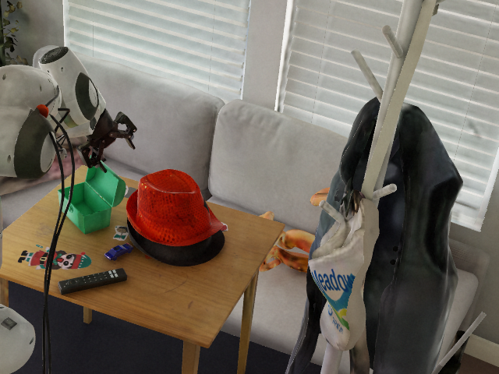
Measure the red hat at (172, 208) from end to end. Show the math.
Physical span ≈ 17.4 cm
Opposite edges: (137, 231), (200, 191)
Span in the image = √((200 - 137)² + (231 - 191)²) = 75 px
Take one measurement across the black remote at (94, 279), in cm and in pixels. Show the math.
Physical span ≈ 15.1 cm
Opposite edges: (58, 288), (126, 273)
Span in the image = √((126 - 58)² + (288 - 273)²) = 70 px
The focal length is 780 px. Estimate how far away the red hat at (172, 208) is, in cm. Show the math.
Distance = focal length · physical span / span in the image = 780 · 17.4 / 75 = 181.0 cm
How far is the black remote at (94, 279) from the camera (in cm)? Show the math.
Distance = focal length · physical span / span in the image = 780 · 15.1 / 70 = 168.3 cm
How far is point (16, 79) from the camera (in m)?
1.305
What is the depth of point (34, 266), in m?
1.758
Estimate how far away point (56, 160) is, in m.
3.038
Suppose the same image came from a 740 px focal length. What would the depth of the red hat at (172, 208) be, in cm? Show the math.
Distance = focal length · physical span / span in the image = 740 · 17.4 / 75 = 171.7 cm
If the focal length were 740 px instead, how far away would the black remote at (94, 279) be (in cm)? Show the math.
Distance = focal length · physical span / span in the image = 740 · 15.1 / 70 = 159.6 cm
